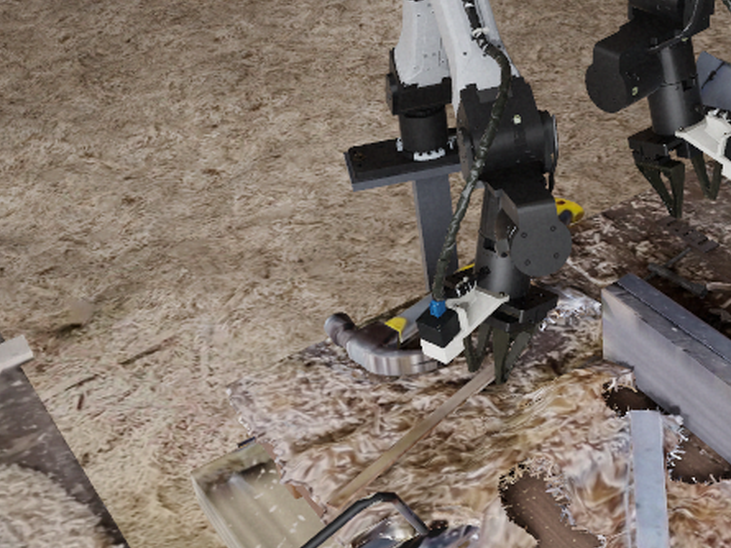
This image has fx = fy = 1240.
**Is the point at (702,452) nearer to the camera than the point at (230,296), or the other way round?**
the point at (702,452)

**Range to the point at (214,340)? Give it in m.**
2.62 m

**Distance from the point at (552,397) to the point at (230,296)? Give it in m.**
1.64 m

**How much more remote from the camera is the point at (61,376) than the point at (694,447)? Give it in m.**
1.45 m

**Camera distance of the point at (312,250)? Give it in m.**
2.86 m

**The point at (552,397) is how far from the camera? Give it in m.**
1.17 m

